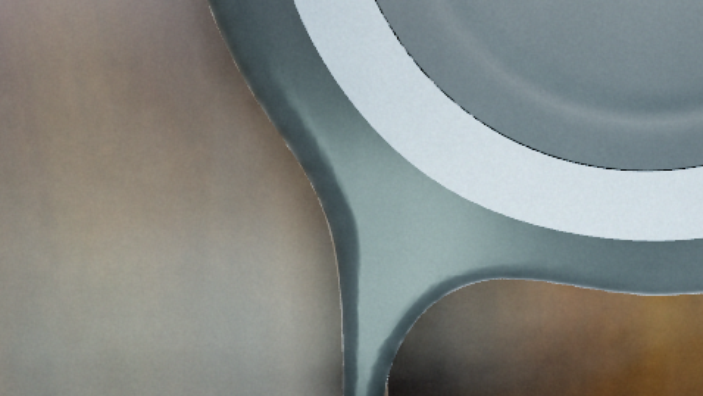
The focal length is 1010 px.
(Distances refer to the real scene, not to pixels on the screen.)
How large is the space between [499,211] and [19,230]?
75 millimetres

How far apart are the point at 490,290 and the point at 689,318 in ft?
0.094

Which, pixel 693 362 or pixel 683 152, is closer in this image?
pixel 683 152

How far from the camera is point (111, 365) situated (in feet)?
0.483

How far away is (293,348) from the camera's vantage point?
5.72 inches

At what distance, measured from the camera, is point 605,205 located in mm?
96

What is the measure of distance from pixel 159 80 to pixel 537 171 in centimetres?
5.9

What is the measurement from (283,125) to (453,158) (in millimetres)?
17

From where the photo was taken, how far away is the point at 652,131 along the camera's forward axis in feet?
0.305

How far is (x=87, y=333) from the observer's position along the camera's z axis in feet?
0.478

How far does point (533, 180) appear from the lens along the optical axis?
0.095 metres

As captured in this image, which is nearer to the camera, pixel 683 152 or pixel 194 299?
pixel 683 152

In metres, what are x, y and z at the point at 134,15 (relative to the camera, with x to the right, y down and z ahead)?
(-0.028, -0.023, 0.132)

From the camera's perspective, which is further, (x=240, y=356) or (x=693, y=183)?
(x=240, y=356)

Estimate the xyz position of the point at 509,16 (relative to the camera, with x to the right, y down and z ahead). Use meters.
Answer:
(0.014, -0.016, 0.090)

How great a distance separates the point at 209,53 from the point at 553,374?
0.217ft

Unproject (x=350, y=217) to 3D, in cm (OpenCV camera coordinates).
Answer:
(0.0, 0.2, 9.9)

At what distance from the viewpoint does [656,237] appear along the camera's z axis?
0.318 ft

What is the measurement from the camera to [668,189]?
0.095m

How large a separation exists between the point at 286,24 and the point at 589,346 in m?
0.074

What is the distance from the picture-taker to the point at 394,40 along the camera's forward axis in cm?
9.1
